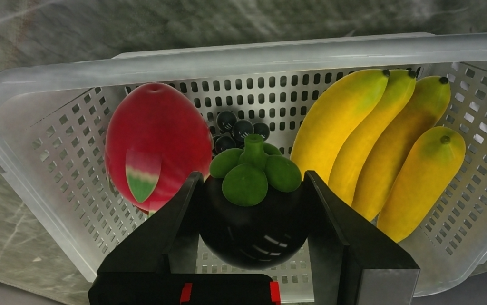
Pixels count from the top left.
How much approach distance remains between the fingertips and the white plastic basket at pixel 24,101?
Roughly 1.8 centimetres ahead of the tips.
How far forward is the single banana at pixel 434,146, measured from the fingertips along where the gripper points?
I'd say 3.8 centimetres.
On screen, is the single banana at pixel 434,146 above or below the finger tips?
The single banana at pixel 434,146 appears above the finger tips in the image.
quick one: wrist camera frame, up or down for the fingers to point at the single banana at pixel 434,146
Looks like up.
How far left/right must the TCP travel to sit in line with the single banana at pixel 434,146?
My estimate is 12.4 centimetres right.
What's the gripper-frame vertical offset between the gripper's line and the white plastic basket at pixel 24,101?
Should be 4.9 centimetres up.
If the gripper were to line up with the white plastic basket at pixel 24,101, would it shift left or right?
Easy: left.
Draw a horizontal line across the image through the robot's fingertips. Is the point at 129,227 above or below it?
The point at 129,227 appears below the robot's fingertips in the image.
